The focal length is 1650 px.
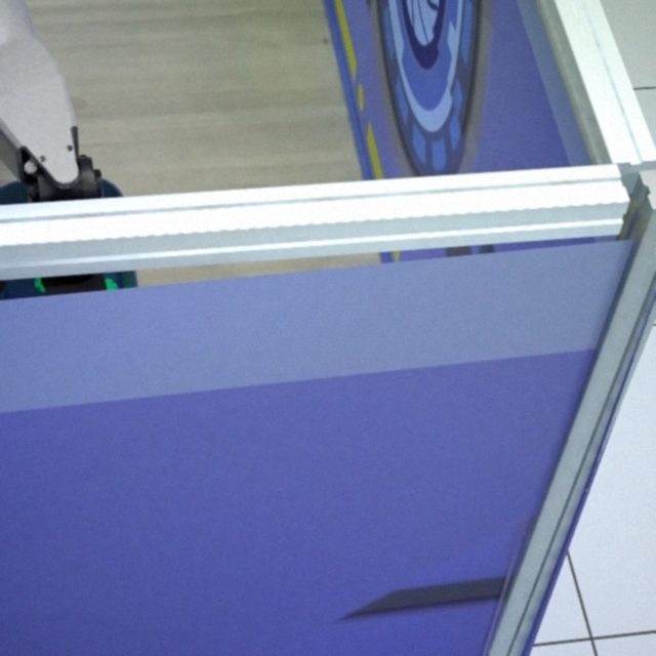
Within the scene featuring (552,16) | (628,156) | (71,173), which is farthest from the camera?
(71,173)

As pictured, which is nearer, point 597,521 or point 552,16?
point 552,16

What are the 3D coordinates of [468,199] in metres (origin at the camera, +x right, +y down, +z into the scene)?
(0.089, -0.081, 1.037)

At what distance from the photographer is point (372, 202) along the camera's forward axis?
1033 millimetres

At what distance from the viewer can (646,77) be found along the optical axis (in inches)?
133.64

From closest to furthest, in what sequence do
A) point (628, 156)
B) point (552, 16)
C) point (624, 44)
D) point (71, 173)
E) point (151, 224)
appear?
1. point (151, 224)
2. point (628, 156)
3. point (552, 16)
4. point (71, 173)
5. point (624, 44)

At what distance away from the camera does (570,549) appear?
2.690 m

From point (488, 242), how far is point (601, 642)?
166.1 cm

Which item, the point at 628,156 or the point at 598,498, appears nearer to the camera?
the point at 628,156

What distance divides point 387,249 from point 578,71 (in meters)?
0.195

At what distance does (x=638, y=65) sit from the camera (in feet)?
11.206

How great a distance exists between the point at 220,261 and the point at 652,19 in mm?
2659

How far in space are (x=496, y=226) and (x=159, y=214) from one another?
214 mm

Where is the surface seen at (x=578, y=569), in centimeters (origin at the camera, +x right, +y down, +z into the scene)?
(40.5, 39.0, 266.8)

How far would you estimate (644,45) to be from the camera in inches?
135.97

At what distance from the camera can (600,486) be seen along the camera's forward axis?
2.770 metres

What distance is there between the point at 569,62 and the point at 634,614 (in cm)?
165.1

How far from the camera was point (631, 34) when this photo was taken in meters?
3.473

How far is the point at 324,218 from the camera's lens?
1.019 metres

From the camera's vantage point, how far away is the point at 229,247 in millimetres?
1025

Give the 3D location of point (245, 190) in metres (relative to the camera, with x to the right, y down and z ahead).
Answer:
(-0.051, -0.086, 1.029)

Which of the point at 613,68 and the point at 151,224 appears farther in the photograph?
the point at 613,68

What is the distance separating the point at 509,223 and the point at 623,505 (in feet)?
5.834
